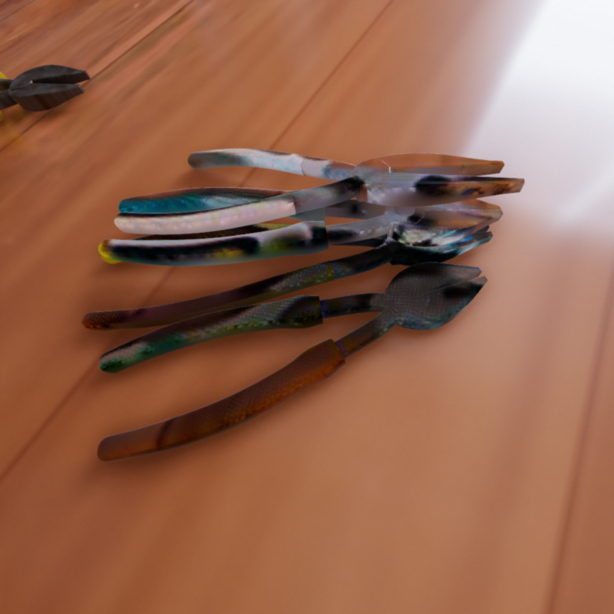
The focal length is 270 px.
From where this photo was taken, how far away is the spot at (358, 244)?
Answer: 13.7 centimetres
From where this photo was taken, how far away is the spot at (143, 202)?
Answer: 14.2 centimetres
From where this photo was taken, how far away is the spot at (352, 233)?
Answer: 12.0 centimetres
